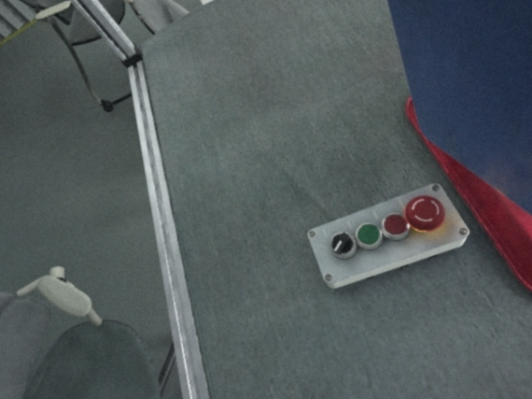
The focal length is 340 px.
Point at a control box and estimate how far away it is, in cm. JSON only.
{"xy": [423, 211], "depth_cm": 35.6}
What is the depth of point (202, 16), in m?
0.791
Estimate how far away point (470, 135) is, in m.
0.312
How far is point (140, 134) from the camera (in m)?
0.716
